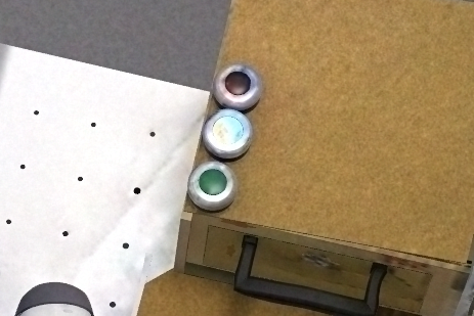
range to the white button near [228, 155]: 4.4 m
